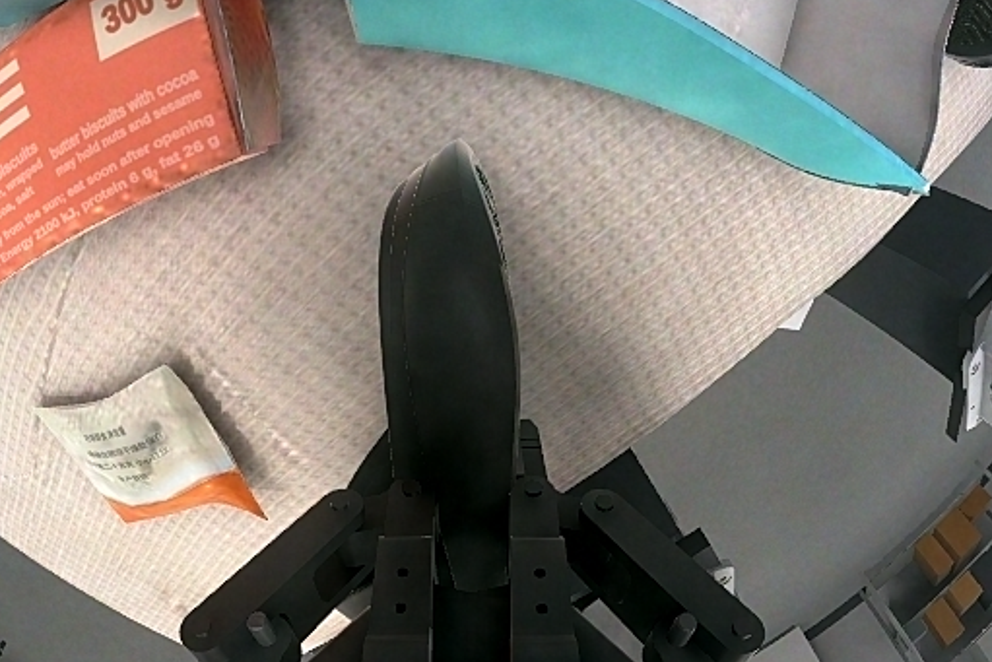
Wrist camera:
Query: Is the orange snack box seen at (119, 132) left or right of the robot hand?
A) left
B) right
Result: A
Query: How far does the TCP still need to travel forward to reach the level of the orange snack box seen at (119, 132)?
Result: 15 mm.
